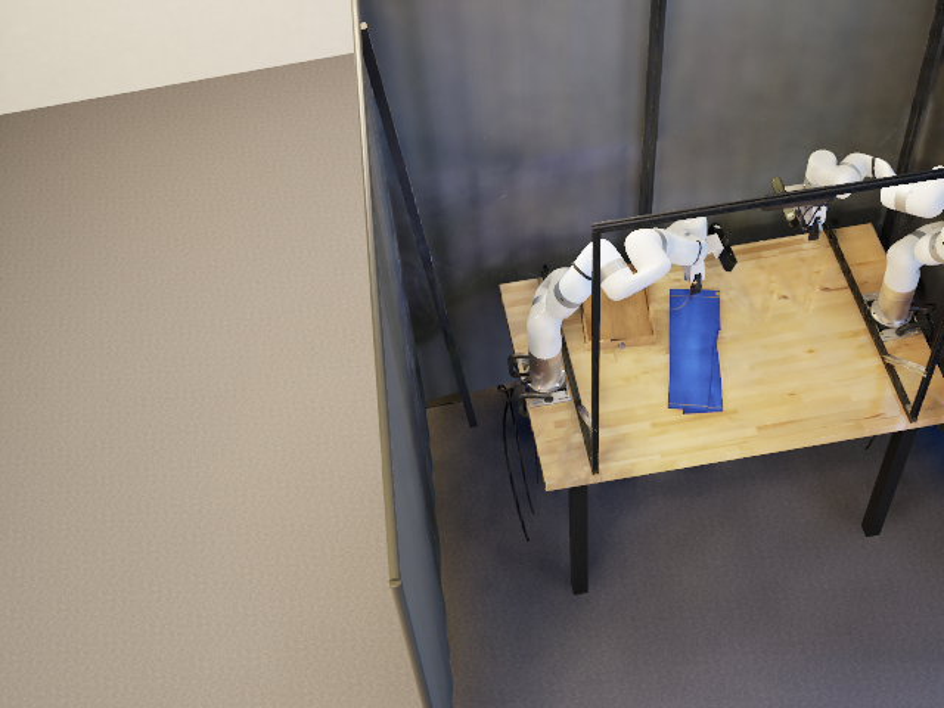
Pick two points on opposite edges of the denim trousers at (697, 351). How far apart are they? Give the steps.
Actual span ≈ 14.8 cm
Edges: (669, 351), (718, 351)
Span in pixels = 718 - 669 = 49 px
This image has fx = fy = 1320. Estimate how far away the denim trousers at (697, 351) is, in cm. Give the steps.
Distance from the camera = focal length · actual span / span in pixels = 1320 · 14.8 / 49 = 398.7 cm
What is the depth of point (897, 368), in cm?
395.8
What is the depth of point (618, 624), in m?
4.39
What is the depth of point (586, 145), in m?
4.10
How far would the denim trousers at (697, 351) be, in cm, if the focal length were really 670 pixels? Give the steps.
Distance from the camera = focal length · actual span / span in pixels = 670 · 14.8 / 49 = 202.4 cm
